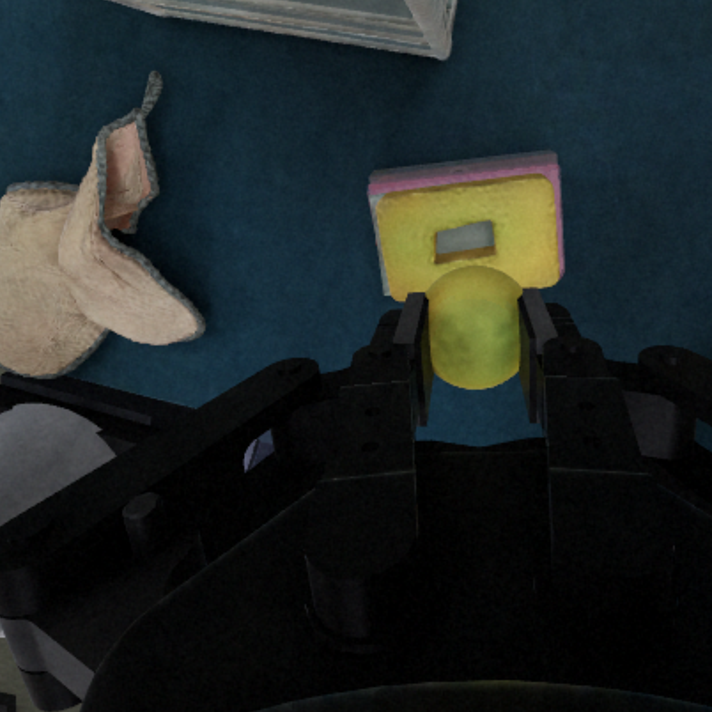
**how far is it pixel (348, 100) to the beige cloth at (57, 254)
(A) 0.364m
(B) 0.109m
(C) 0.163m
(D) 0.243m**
D

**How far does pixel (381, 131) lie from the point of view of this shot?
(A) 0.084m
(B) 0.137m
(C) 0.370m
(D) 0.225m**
C

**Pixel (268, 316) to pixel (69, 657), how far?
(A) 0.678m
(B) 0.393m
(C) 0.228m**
B

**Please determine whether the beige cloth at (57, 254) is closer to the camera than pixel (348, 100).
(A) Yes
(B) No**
B

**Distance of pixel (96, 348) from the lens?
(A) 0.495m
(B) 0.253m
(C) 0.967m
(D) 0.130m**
A

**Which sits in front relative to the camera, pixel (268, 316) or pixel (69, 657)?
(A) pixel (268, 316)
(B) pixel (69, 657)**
B

